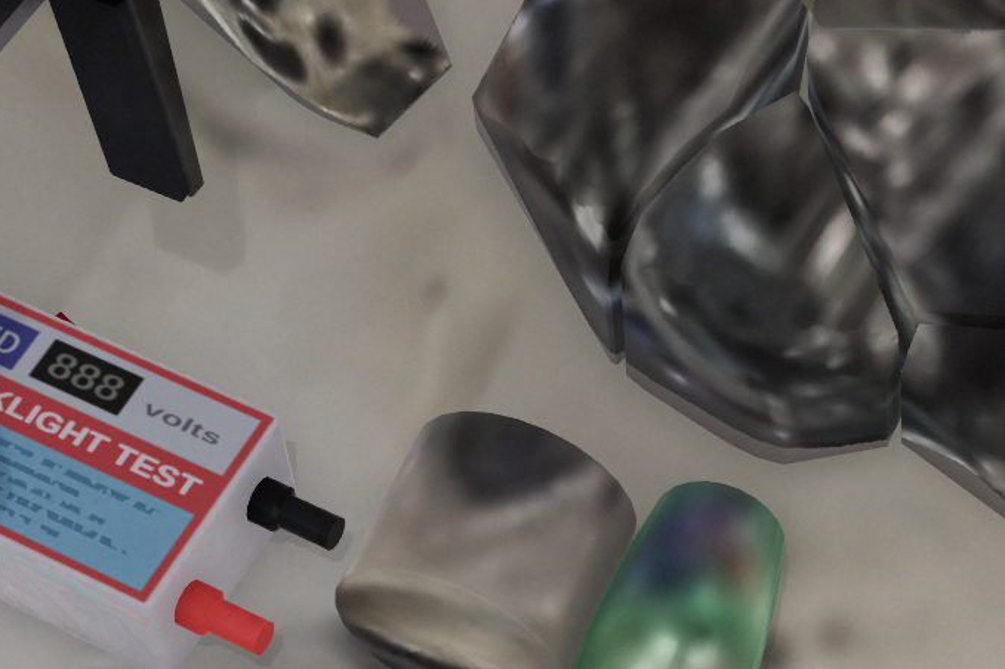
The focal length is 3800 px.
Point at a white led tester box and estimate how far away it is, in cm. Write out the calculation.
Location: (139, 548)
Edges: (25, 612), (148, 358)
Span in the image = √((148 - 25)² + (612 - 358)²) = 282 px
Actual span ≈ 6.3 cm
Depth = focal length × actual span / span in the image = 3800 × 6.3 / 282 = 84.9 cm
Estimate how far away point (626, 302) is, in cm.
85.4
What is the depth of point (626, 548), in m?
0.822
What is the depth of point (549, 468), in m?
0.805
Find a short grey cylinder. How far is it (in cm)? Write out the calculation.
Location: (466, 503)
Edges: (379, 506), (593, 613)
Span in the image = √((593 - 379)² + (613 - 506)²) = 239 px
Actual span ≈ 5.1 cm
Depth = focal length × actual span / span in the image = 3800 × 5.1 / 239 = 81.1 cm
